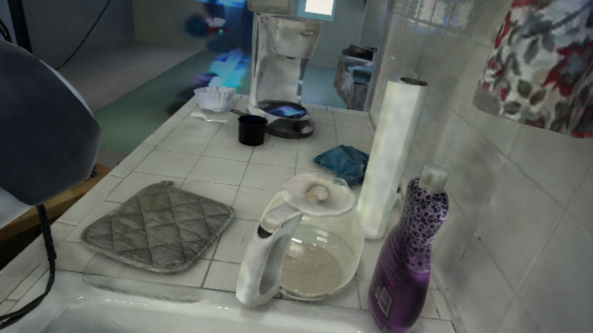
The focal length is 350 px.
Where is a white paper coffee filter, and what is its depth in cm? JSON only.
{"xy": [224, 96], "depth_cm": 107.3}
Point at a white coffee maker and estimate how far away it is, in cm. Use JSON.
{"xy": [285, 40], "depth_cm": 89.7}
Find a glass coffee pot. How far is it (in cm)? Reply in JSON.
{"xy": [300, 247], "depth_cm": 43.4}
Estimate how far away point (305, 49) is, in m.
0.918
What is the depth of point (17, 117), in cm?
18.4
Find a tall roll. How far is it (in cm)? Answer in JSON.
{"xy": [383, 184], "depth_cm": 57.2}
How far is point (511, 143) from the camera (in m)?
0.428
